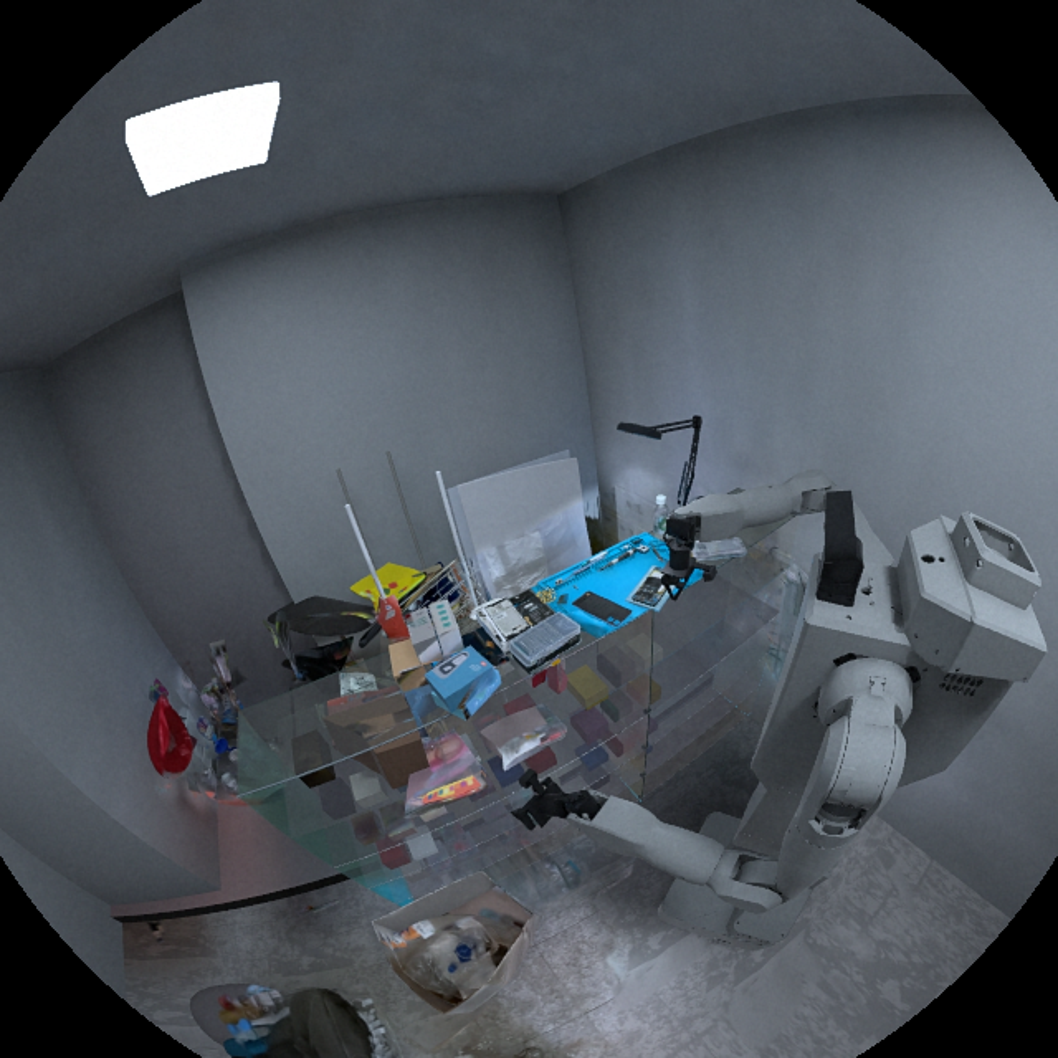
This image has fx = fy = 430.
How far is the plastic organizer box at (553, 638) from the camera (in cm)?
107.2
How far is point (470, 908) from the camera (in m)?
1.366
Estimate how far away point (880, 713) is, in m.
0.386
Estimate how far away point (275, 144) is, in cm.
65.8
